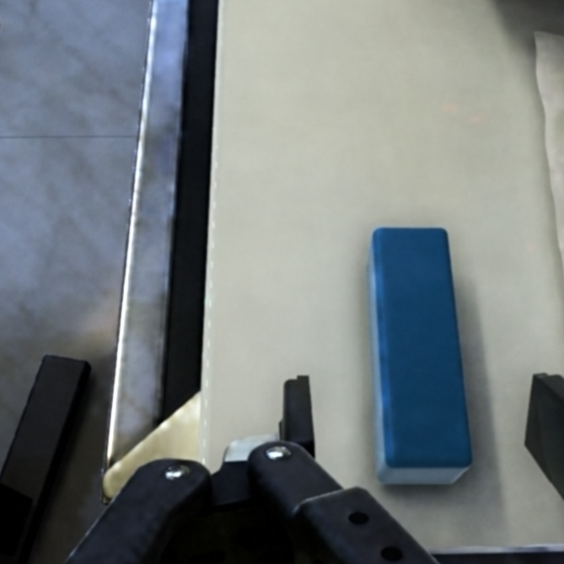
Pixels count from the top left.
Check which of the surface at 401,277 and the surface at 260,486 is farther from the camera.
Probably the surface at 401,277.
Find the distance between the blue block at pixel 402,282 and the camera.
Somewhere near 191 mm.
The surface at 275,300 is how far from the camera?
217 mm, roughly.
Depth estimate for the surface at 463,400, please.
The camera is 172 mm from the surface at 463,400.
